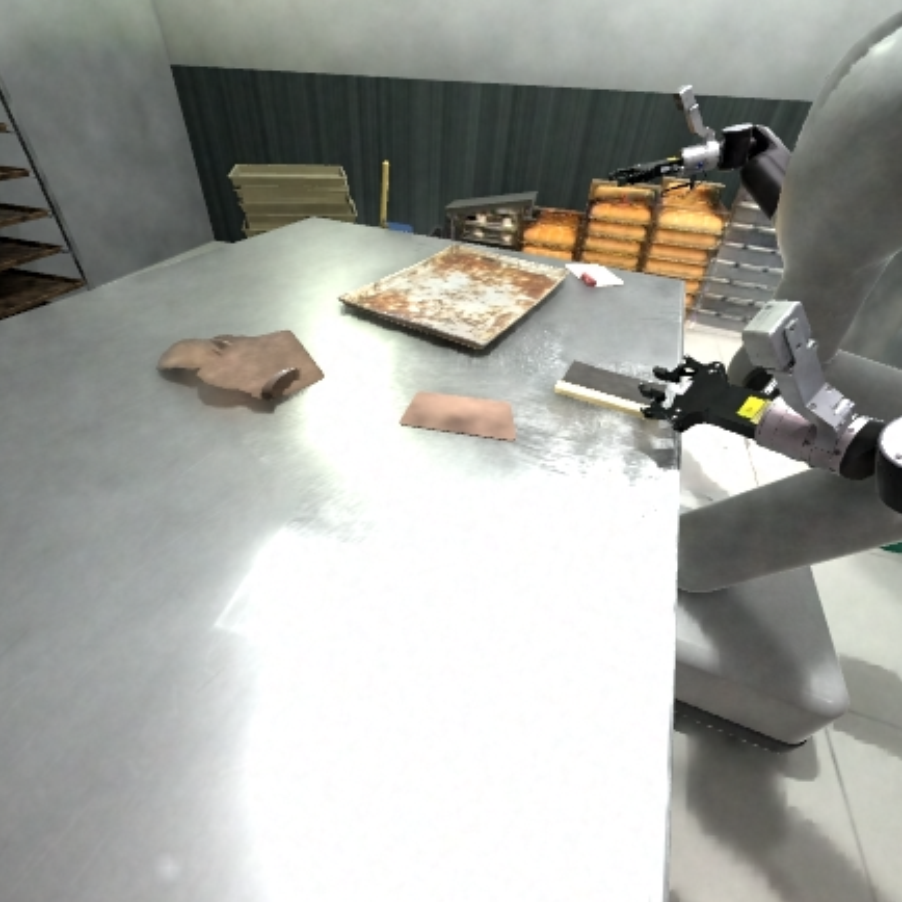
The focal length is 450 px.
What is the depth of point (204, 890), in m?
0.250
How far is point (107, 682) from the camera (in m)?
0.332
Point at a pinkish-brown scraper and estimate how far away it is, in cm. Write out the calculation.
Position in the image: (470, 412)
Endpoints: (408, 407), (513, 422)
Apparent size = sqrt((513 - 408)^2 + (422 - 407)^2) = 106 px
Physical size: about 14.5 cm
Depth = focal length * physical size / apparent size = 450 * 14.5 / 106 = 61.6 cm
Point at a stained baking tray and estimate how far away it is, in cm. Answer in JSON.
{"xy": [479, 306], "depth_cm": 90.6}
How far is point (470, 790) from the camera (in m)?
0.291
